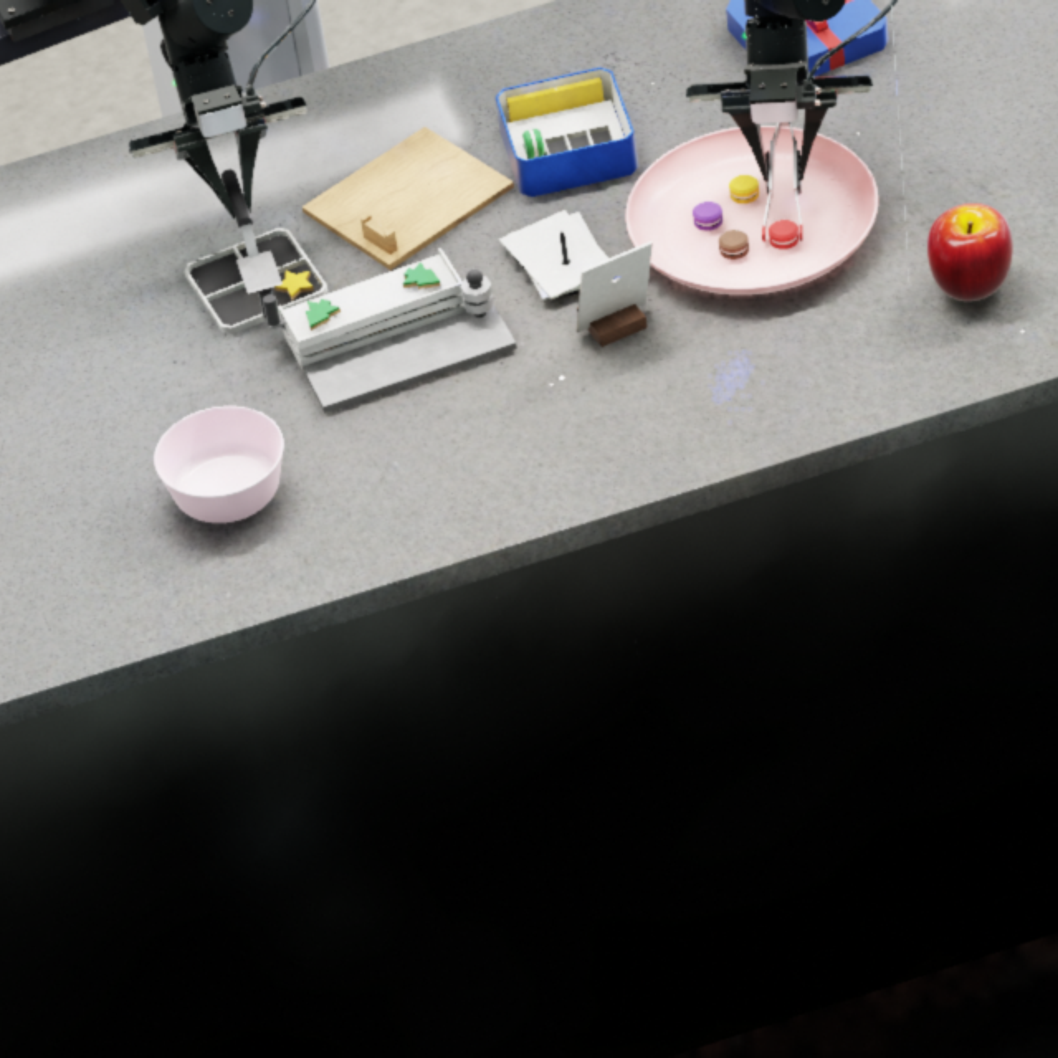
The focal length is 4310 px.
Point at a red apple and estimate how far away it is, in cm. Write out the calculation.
Position in the image: (967, 228)
Endpoints: (970, 203), (970, 300)
Size in pixels = 300 - 203 = 97 px
Actual size ≈ 8.8 cm
Depth = focal length · actual size / size in pixels = 4310 · 8.8 / 97 = 391.0 cm
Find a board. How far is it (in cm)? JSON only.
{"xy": [405, 214], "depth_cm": 417.1}
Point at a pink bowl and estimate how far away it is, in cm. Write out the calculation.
Position in the image: (217, 470)
Endpoints: (154, 464), (280, 464)
Size in pixels = 280 - 154 = 126 px
Actual size ≈ 11.8 cm
Depth = focal length · actual size / size in pixels = 4310 · 11.8 / 126 = 403.6 cm
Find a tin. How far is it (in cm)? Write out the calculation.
Position in the image: (579, 149)
Endpoints: (504, 145), (629, 118)
Size in pixels = √((629 - 504)² + (145 - 118)²) = 128 px
Actual size ≈ 12.4 cm
Depth = focal length · actual size / size in pixels = 4310 · 12.4 / 128 = 417.5 cm
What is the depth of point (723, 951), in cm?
430.8
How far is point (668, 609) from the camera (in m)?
3.968
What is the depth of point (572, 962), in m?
4.258
